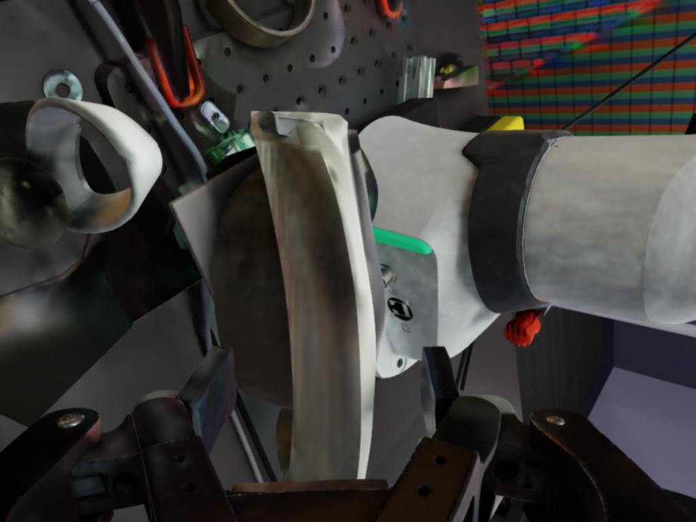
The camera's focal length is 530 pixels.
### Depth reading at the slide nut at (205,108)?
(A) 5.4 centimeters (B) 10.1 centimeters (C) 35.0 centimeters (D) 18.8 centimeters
(C)

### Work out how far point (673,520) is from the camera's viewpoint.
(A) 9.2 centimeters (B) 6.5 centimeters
(A)

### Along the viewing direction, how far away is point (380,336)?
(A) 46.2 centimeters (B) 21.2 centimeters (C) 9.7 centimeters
(B)

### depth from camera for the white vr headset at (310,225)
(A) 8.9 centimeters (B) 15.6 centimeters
(B)

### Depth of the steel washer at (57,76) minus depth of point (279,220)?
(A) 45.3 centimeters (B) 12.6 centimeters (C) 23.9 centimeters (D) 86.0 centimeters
(B)

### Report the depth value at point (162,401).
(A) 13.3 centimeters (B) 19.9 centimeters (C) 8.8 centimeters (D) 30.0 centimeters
(A)

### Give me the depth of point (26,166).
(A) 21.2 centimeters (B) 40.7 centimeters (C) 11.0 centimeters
(A)

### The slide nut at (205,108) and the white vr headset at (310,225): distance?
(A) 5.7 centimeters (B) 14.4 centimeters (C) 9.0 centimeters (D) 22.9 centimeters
(D)

